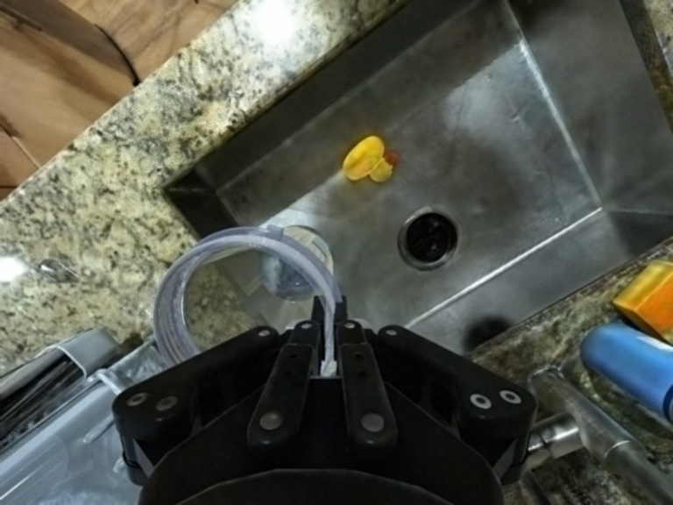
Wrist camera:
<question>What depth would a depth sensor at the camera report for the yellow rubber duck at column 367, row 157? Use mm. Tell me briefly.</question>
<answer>Estimated at 397 mm.</answer>
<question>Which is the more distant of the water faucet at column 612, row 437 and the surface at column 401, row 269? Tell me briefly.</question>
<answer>The surface at column 401, row 269, I'd say.</answer>
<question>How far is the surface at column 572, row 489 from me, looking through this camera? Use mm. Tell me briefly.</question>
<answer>Roughly 296 mm.</answer>
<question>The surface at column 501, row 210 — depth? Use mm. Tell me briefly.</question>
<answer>Somewhere near 470 mm.</answer>
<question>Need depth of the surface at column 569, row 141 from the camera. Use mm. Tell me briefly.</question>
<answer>The surface at column 569, row 141 sits about 440 mm away.</answer>
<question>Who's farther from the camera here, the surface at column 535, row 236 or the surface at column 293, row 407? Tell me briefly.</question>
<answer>That's the surface at column 535, row 236.</answer>
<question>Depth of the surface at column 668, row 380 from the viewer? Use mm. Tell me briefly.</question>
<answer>Estimated at 255 mm.</answer>
